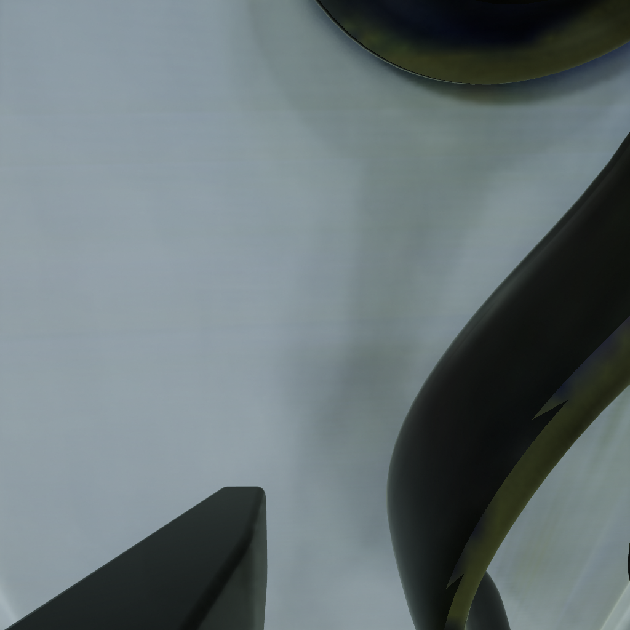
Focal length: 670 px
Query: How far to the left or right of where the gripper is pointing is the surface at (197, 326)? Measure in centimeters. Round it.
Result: 3 cm to the left
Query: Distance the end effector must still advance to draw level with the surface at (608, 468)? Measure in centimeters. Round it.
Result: around 9 cm
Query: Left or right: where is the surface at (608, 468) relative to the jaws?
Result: right
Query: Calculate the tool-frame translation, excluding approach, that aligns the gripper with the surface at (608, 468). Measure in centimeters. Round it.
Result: 6 cm to the right / 3 cm down
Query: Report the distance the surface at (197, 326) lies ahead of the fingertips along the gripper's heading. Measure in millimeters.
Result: around 57 mm
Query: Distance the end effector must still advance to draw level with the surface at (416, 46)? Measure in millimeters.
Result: around 30 mm
